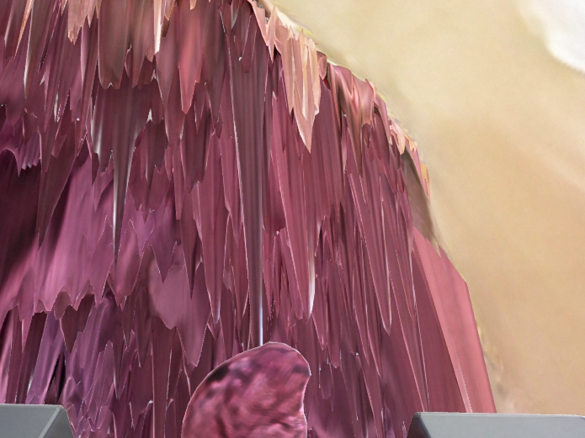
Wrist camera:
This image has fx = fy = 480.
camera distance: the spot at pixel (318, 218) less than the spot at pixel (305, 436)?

Nope.

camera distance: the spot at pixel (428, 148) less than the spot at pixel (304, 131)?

Nope.

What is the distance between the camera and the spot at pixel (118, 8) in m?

0.266 meters.

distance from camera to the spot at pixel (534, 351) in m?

0.236 meters.

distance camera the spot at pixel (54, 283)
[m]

0.235 meters.

